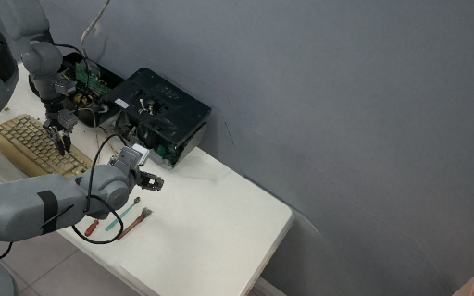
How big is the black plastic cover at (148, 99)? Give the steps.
Actual span ≈ 30.7 cm
Edge pixels: (121, 82), (196, 129)
Span in the image = √((196 - 121)² + (129 - 82)²) = 89 px
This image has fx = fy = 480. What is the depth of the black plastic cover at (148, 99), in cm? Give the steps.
Depth = focal length × actual span / span in the image = 480 × 30.7 / 89 = 165.6 cm
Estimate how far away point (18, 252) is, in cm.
182.6
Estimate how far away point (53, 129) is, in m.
1.39
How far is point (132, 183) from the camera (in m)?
1.03
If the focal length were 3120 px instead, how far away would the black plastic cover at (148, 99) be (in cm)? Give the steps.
Depth = focal length × actual span / span in the image = 3120 × 30.7 / 89 = 1076.2 cm
